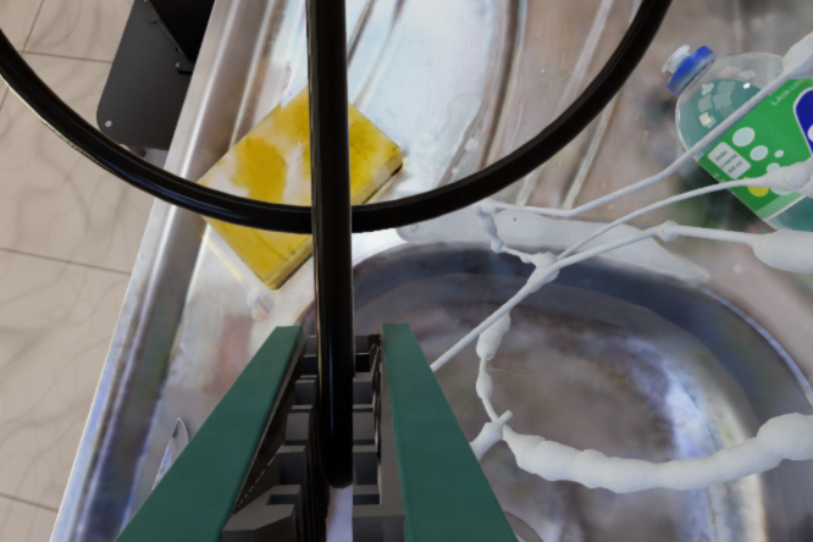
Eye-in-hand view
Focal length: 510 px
The arm's lateral step to align the jaws with the stainless sink bowl seen at 715,310 is 0.200 metres to the right.
From the look of it, the stainless sink bowl seen at 715,310 is 0.286 metres from the camera.
